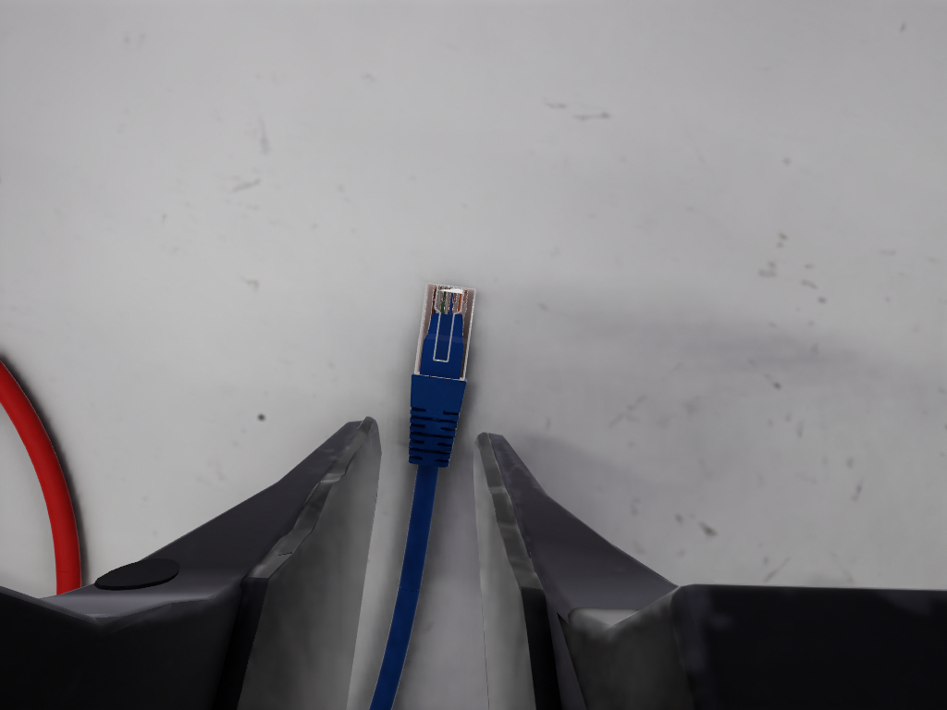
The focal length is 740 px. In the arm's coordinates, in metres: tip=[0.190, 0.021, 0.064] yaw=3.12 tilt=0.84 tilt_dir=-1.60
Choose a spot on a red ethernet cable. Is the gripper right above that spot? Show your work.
Red ethernet cable: pixel (32, 429)
Going straight down, the gripper lands at: (429, 402)
Gap right in the image ≈ -0.094 m
Gap up in the image ≈ -0.007 m
Image right, in the arm's axes = (cos(yaw), sin(yaw)) = (cos(3.12), sin(3.12)) = (-1.000, 0.022)
Image up, in the arm's axes = (-sin(yaw), cos(yaw)) = (-0.022, -1.000)
Move = gap right · image right + gap up · image up = -0.094 · (-1.000, 0.022) + (-0.007) · (-0.022, -1.000) = (0.094, 0.005) m
Goal = tip + move = (0.190, 0.021) + (0.094, 0.005) = (0.284, 0.026) m
Length of the move = √(0.094² + 0.005²) = 0.094 m
Lined up (within 0.02 m)? 0.094 ≥ 0.02, so no
